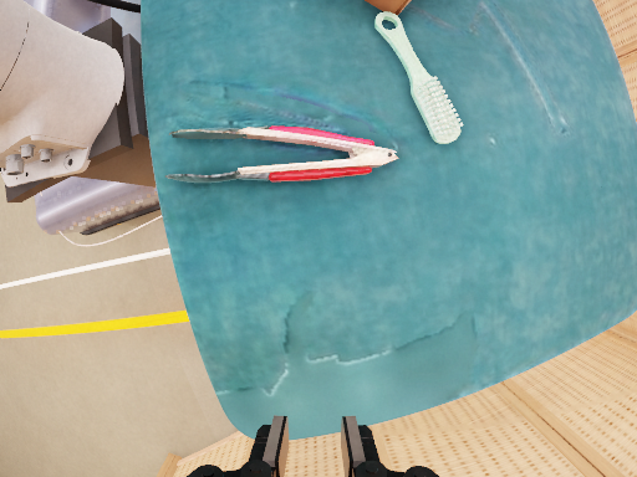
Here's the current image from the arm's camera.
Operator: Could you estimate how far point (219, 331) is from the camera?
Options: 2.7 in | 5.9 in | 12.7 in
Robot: 12.7 in
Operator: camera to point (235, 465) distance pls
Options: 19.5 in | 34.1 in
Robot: 34.1 in
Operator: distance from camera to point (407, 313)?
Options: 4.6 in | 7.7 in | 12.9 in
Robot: 12.9 in
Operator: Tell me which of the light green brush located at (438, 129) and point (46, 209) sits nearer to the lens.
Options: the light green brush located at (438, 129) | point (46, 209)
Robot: the light green brush located at (438, 129)
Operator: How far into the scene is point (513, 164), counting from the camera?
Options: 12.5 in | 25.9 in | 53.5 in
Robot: 12.5 in
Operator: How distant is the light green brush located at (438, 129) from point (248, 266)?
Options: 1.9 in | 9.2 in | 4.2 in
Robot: 9.2 in
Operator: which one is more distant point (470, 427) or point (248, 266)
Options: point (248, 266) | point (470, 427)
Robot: point (470, 427)
